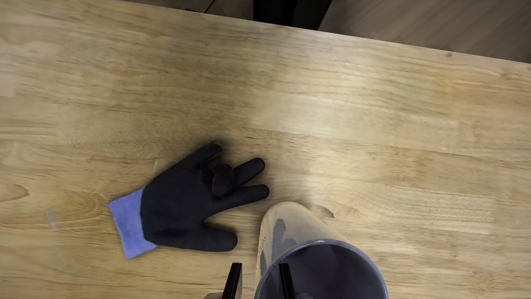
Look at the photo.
Prompt: Work out how far the black glove near (180, 192) is from the camera's viewpoint. Use mm.
Response: 223 mm.

Prompt: What's the z-distance of the spot at (101, 152) from the camera? Use mm.
Response: 232 mm.

Prompt: What is the distance that the fingertips are from the spot at (60, 213)? Use mm.
Response: 259 mm.

Prompt: What left/right and up/down correction puts the black glove near (180, 192) dead ahead of the jaws? Use mm.
Response: 96 mm left, 41 mm up.

Prompt: Compute the distance along the gripper's forward axis from the finger tips to the spot at (64, 188). Use mm.
Response: 92 mm.

Prompt: Please state the horizontal and vertical adjustment that aligns the gripper's axis with the spot at (101, 152). Use mm.
Response: 196 mm left, 88 mm up.

Prompt: For alignment with the spot at (64, 188), would you move the gripper left or right?
Response: Left.

